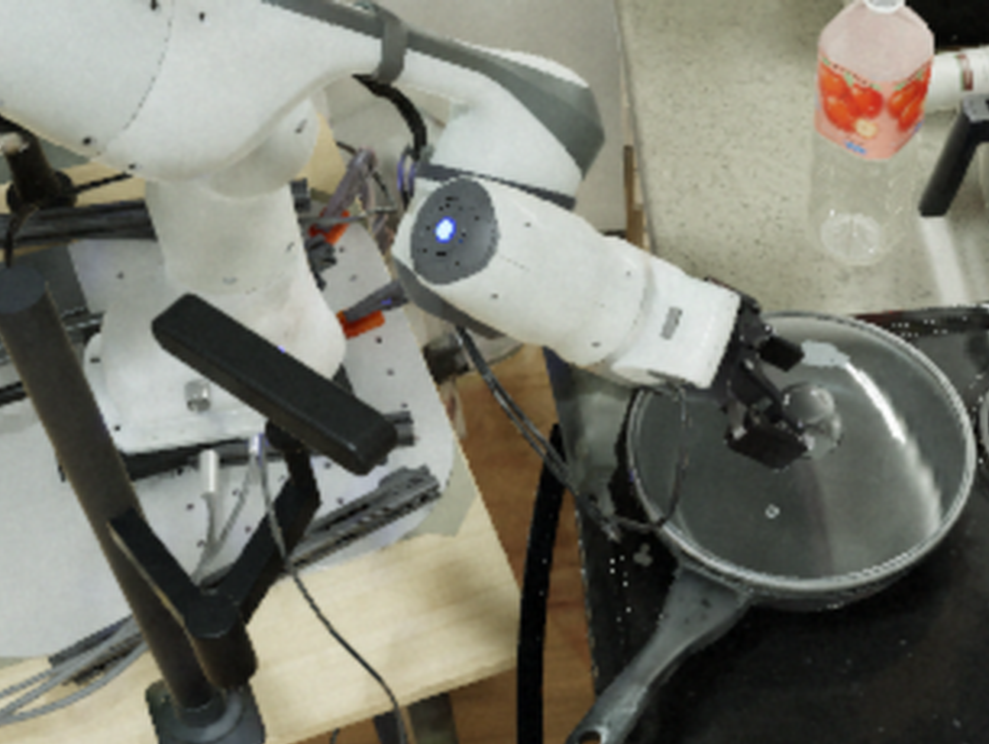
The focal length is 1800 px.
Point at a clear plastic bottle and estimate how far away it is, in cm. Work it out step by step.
Position in the image: (858, 192)
Opposite edges: (814, 128), (921, 138)
Size in the image = √((921 − 814)² + (138 − 128)²) = 107 px
True size ≈ 9.7 cm
Distance from the camera = focal length × true size / size in the image = 1800 × 9.7 / 107 = 163.2 cm
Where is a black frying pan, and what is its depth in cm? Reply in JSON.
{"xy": [683, 632], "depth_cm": 127.7}
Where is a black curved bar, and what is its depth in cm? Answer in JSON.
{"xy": [528, 684], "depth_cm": 140.9}
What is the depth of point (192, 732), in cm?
140.8
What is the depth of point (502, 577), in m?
1.52
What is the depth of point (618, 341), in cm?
115.4
